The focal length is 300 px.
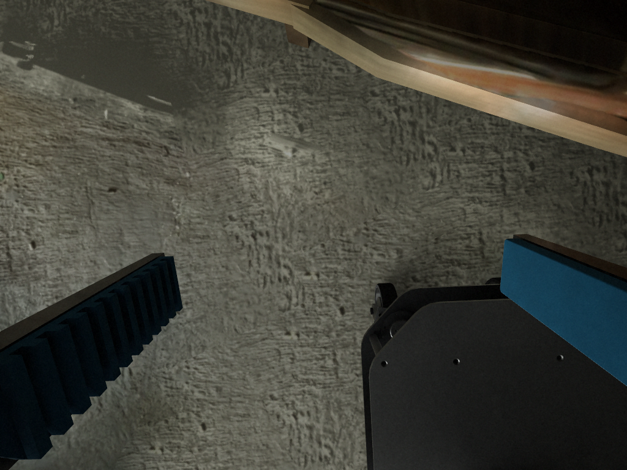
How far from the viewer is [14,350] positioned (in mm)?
43

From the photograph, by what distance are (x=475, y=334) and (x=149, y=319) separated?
0.647 meters

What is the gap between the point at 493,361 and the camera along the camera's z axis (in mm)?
586

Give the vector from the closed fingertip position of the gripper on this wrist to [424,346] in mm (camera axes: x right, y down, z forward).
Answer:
(211, 207, 505)

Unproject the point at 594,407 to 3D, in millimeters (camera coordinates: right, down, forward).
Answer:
(539, 331, 580)

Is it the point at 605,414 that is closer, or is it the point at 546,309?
the point at 546,309

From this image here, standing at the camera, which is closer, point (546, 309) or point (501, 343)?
point (546, 309)

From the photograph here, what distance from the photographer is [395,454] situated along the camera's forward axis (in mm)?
599

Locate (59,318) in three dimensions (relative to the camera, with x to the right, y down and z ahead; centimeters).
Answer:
(-4.4, 1.4, 5.2)

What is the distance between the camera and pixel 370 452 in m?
0.744

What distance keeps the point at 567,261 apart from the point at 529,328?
2.155ft

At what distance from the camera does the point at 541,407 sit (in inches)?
23.00

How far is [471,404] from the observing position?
0.590 meters

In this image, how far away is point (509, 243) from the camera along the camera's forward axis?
0.080m

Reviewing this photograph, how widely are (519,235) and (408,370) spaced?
59.2cm

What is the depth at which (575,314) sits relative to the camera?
2.34 inches

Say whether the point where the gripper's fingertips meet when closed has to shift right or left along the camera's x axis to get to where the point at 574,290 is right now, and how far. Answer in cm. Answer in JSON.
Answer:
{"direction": "right", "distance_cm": 4.5}

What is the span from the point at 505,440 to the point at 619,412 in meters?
0.220

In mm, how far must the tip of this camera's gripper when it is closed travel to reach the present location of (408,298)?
699

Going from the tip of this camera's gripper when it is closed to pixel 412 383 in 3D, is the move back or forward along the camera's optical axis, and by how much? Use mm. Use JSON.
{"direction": "forward", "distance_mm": 508}

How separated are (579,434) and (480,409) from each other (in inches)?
7.58

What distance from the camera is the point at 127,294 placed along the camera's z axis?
2.54 inches

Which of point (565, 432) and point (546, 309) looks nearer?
point (546, 309)

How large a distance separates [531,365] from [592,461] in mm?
218

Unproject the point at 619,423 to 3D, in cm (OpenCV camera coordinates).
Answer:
(58.5, 36.0, 57.9)
